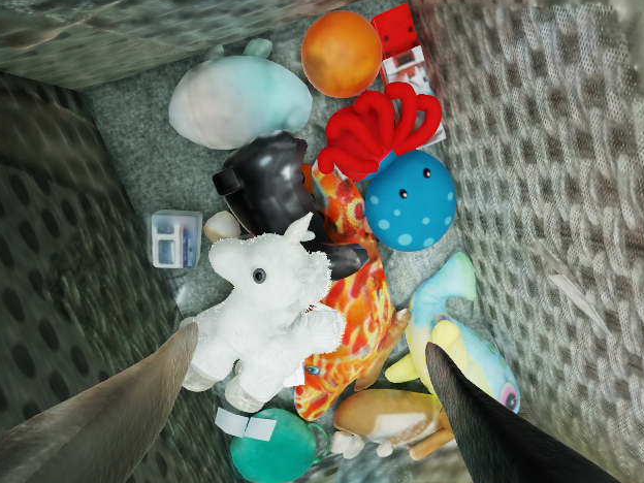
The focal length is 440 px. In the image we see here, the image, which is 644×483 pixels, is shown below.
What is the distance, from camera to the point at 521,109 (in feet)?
1.04

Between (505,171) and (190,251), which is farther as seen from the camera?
(190,251)

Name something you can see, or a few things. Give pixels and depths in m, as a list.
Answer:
- white stuffed toy unicorn (271, 317): 0.384 m
- toy orange (353, 53): 0.367 m
- small box (183, 243): 0.409 m
- green plush toy (263, 452): 0.451 m

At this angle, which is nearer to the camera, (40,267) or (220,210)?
(40,267)

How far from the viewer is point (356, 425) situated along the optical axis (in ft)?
1.53

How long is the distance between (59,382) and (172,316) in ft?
0.58

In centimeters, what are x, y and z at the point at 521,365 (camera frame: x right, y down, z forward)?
(21.6, 13.5, 47.0)

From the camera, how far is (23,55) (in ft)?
0.96

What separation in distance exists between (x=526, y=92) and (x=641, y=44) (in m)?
0.10

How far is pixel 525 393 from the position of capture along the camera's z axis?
487 mm

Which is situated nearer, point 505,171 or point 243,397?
point 505,171

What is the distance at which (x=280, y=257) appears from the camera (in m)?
0.34

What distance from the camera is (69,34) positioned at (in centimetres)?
28.4

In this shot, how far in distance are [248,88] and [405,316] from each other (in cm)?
27.6

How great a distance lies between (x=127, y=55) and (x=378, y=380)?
0.42m

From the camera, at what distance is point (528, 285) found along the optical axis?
396mm

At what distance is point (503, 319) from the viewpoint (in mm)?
474

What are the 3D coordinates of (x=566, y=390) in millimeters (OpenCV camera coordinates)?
(226, 138, 402)
